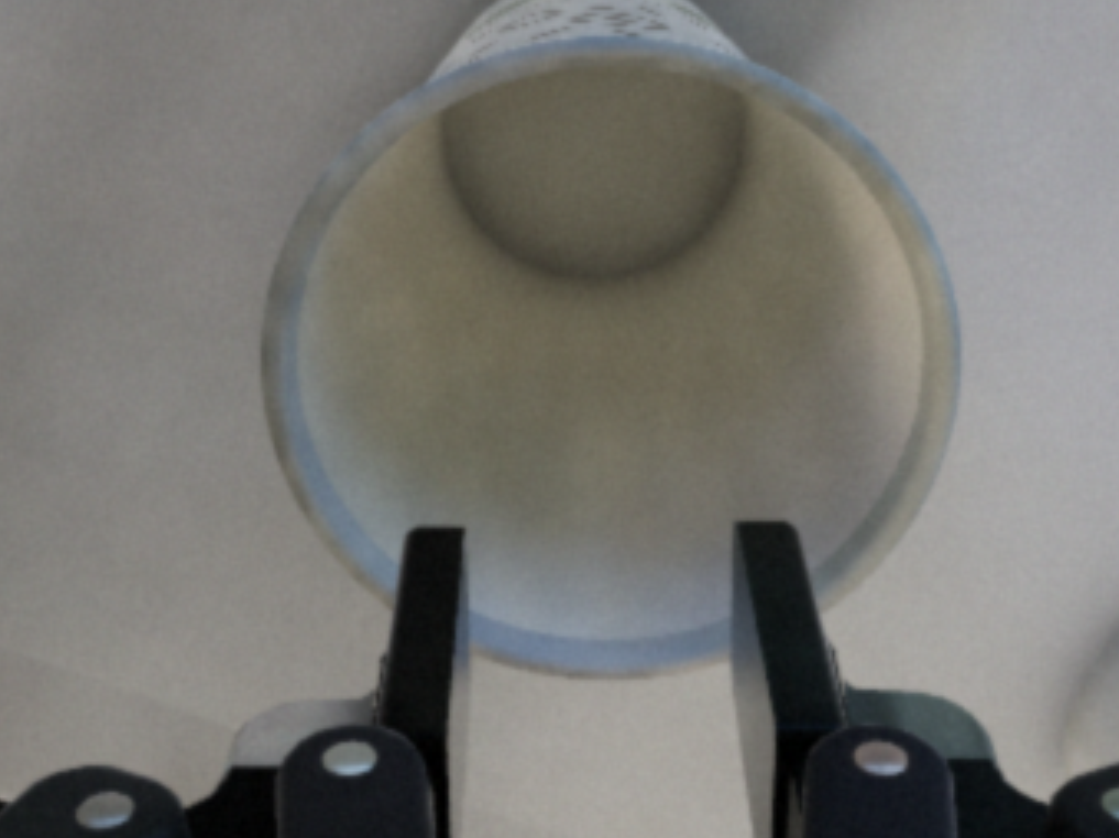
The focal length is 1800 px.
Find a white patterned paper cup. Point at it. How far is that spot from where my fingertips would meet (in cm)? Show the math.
Where the fingertips would meet: pixel (606, 602), depth: about 18.8 cm
White patterned paper cup: pixel (542, 212), depth: about 32.9 cm
Forward = object depth - fingertip depth = 32.9 - 18.8 = 14.1 cm
Right of the fingertips: about -0.9 cm
Down from the fingertips: about -5.9 cm
Total distance = sqrt(forward^2 + right^2 + down^2) = sqrt(14.1^2 + (-0.9)^2 + (-5.9)^2) = 15.3 cm
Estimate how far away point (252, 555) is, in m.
0.372
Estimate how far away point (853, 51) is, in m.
0.324
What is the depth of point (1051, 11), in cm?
32.0
